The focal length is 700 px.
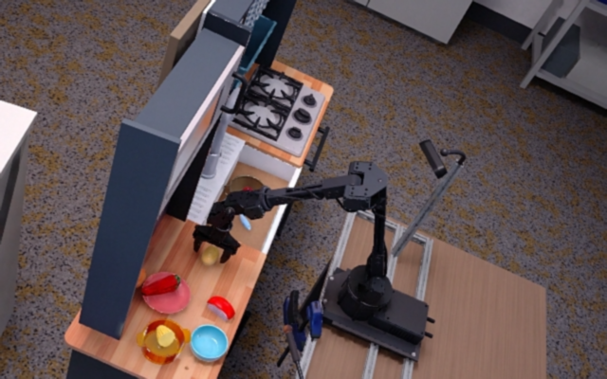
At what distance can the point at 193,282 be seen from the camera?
4.737 ft

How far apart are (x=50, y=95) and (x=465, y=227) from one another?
5.232 ft

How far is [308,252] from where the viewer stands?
2.33m

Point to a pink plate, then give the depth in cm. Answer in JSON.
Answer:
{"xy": [179, 295], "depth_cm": 140.8}

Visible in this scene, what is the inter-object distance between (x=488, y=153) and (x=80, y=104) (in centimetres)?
173.0

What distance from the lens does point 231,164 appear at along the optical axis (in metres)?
1.71

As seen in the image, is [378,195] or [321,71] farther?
[321,71]

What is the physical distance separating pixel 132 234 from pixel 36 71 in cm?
159.2

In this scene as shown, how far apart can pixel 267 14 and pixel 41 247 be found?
924mm

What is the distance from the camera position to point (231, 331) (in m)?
1.40

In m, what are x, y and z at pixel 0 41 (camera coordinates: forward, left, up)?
(2.493, 1.087, 0.532)

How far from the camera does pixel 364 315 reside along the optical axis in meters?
1.46

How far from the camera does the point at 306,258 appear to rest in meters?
2.31

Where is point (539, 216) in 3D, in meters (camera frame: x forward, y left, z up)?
(2.890, -0.980, -0.112)

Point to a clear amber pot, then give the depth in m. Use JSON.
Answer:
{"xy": [146, 344], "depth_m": 1.312}

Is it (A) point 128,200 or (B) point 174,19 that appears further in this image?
(B) point 174,19

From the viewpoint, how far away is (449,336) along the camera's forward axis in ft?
5.17

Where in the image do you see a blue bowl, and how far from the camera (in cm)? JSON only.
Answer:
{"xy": [204, 345], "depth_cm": 135.2}

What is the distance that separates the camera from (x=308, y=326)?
83.71 inches

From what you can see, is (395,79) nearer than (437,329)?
No
